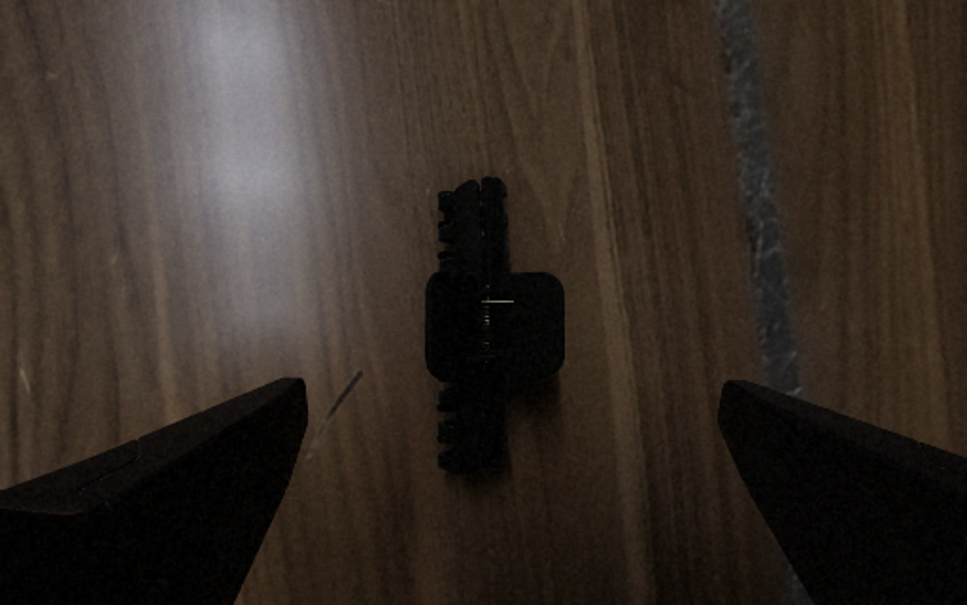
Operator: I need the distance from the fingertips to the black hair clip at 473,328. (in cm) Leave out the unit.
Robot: 6.9
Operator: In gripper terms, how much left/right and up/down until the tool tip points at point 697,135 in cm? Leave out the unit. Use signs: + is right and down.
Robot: (9.3, -5.1)
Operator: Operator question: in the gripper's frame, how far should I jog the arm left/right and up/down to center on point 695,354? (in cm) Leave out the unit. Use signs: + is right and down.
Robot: (9.0, 4.2)
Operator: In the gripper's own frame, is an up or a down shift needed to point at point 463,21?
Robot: up
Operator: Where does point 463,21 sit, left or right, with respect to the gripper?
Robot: left
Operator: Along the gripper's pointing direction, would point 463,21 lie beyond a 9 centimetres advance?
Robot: yep
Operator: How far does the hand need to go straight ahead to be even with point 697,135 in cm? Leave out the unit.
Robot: 15.3
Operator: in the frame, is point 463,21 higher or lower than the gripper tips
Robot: higher
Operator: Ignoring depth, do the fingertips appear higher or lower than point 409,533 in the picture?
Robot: higher
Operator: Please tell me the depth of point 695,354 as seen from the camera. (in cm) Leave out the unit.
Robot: 23.7
